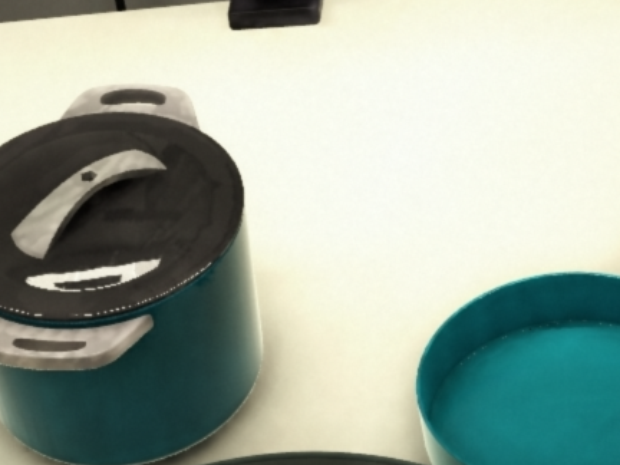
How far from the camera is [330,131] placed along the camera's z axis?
3.610 ft

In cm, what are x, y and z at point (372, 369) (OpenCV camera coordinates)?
(2.4, 5.2, 99.2)

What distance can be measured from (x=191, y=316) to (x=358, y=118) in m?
0.204

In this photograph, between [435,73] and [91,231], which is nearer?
[91,231]

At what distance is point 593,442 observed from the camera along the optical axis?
94.7 centimetres

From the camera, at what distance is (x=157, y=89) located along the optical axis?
1.001 m

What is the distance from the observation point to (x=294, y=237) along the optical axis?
3.455 ft

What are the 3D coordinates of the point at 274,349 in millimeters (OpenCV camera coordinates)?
(-14, 45, 1006)

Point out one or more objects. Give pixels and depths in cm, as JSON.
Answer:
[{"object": "teal pot", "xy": [162, 348], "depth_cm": 92.7}, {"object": "cookware", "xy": [167, 218], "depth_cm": 93.6}]

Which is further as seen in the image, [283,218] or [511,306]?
[283,218]

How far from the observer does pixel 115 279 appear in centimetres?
92.0

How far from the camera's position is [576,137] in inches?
42.52

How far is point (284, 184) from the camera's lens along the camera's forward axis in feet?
3.538

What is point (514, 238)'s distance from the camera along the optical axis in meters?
1.038

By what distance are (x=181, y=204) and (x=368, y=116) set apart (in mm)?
182

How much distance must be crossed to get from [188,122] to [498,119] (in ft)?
0.539

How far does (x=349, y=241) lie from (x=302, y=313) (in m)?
0.044

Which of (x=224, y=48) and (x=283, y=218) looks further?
(x=224, y=48)
